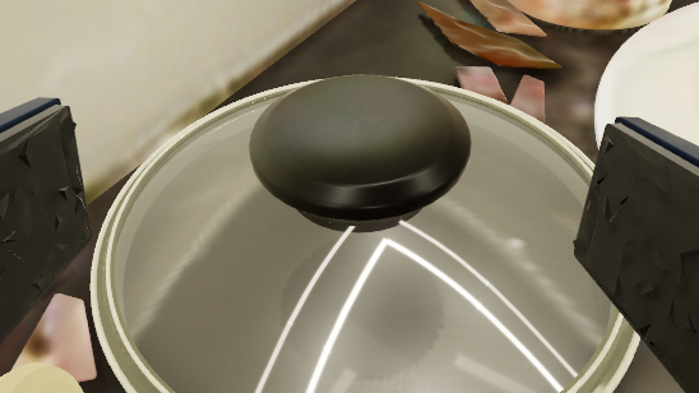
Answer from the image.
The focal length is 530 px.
How far away from the viewer does the small glass lid near (x=323, y=311) sit in centimetres? Just the number.
12.2

depth from camera for the spot at pixel (x=382, y=209)
(in centimetres) Just the number.
11.9

Camera-wise, the spot at pixel (x=564, y=8) or the spot at pixel (x=315, y=128), which is closer?
spot at pixel (x=315, y=128)

What's the camera depth reading for the spot at pixel (x=315, y=161) in centimetres? Just the number.
12.7

depth from camera for the spot at pixel (x=276, y=151)
(in centimetres) Just the number.
13.0

Along the viewing direction, how far away is the spot at pixel (x=484, y=9) in centimetres? Just the number.
27.0

